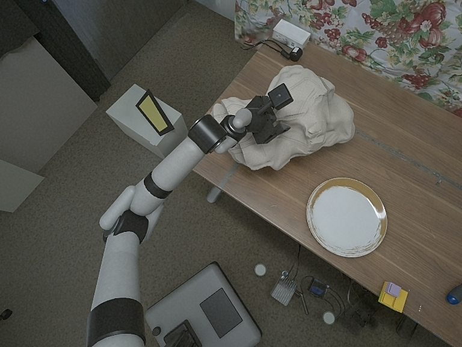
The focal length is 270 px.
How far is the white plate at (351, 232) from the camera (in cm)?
89.1
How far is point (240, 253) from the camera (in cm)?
171.4
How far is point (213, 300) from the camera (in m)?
1.449
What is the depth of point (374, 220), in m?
0.899
